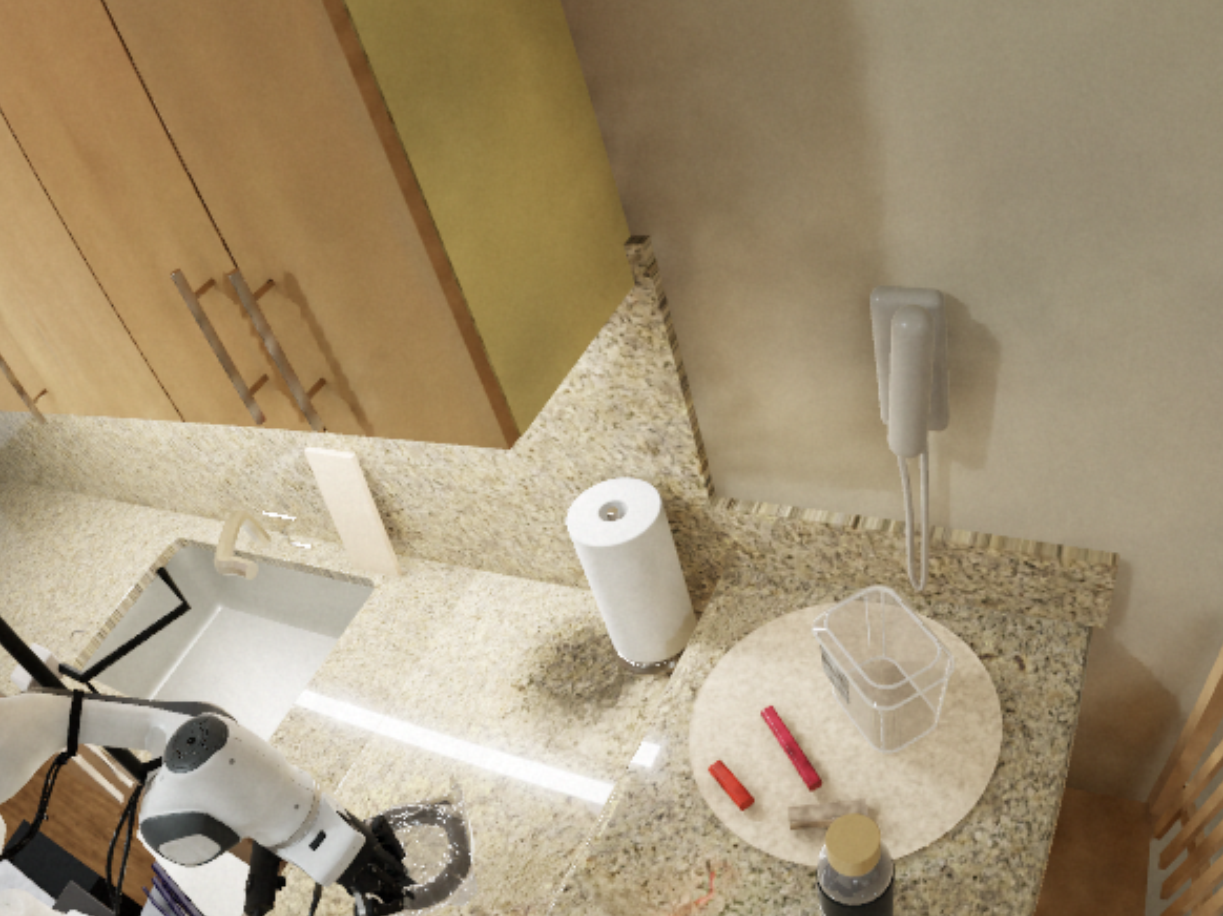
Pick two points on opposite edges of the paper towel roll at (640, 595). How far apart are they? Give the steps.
Real size ≈ 27.6 cm
Edges: (603, 481), (662, 659)
Size in pixels = √((662 − 603)² + (659 − 481)²) = 188 px
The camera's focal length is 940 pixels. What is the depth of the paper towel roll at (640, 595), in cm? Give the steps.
Distance = focal length × real size ÷ size in pixels = 940 × 27.6 ÷ 188 = 138.0 cm
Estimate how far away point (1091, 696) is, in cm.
119.0
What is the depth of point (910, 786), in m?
1.002
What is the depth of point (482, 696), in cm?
143.8
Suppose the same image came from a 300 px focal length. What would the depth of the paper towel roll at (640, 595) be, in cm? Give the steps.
Distance = focal length × real size ÷ size in pixels = 300 × 27.6 ÷ 188 = 44.0 cm
